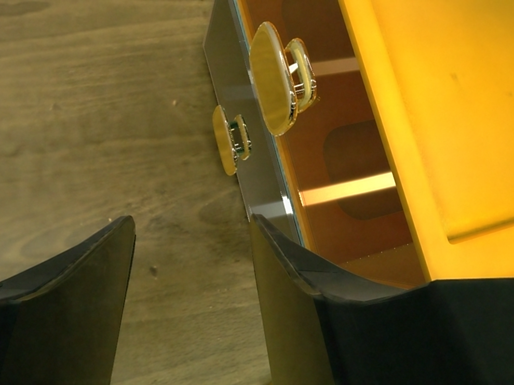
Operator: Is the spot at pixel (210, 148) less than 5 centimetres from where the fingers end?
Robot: No.
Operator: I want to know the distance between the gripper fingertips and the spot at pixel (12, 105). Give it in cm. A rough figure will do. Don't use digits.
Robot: Sixteen centimetres.
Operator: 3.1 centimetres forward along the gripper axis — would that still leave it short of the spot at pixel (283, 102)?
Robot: No.
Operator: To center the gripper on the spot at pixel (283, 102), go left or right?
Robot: Right.
